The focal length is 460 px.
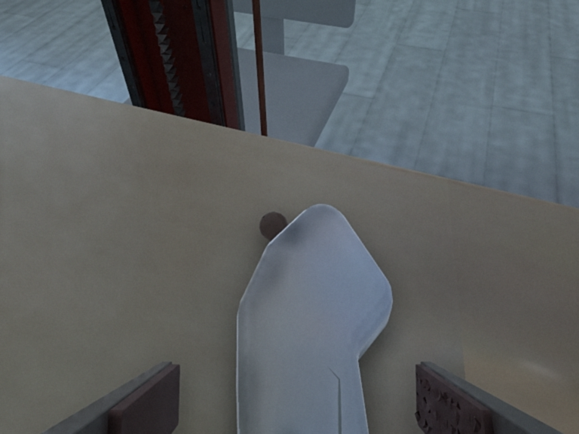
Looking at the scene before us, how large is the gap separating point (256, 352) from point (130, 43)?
0.531 meters

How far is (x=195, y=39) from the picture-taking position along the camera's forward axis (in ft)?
1.877

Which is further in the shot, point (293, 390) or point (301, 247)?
point (301, 247)

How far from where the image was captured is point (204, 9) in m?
0.498

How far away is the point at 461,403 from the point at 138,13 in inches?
23.40

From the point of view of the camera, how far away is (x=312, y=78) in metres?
1.033

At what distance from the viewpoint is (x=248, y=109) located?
95.2 centimetres

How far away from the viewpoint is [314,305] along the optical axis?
0.168 metres

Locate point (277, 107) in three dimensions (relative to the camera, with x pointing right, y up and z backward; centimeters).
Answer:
(-2.4, 22.6, -95.6)

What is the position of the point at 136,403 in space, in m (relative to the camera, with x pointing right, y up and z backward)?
(-0.036, -0.044, -0.110)

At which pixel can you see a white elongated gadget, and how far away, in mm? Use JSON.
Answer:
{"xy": [312, 346], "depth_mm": 158}

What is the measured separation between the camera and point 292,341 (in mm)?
159

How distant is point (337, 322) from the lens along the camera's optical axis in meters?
0.164

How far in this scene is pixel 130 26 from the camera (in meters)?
0.570

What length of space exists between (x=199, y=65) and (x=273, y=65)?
508mm

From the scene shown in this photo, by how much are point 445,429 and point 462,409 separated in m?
0.018

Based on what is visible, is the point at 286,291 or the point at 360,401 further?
the point at 286,291

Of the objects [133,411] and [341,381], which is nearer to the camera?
[133,411]
